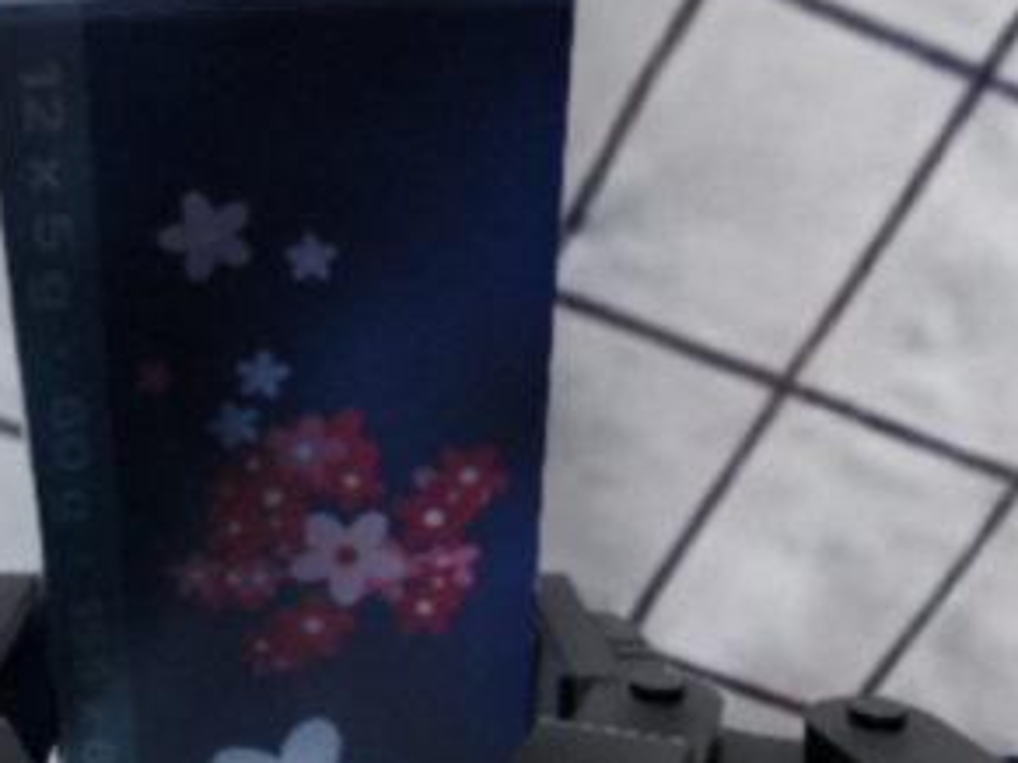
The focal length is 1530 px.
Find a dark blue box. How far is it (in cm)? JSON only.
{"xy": [278, 631], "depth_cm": 15.9}
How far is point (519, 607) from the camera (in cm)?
15.7
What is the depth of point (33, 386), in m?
0.145
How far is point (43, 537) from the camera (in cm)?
15.1
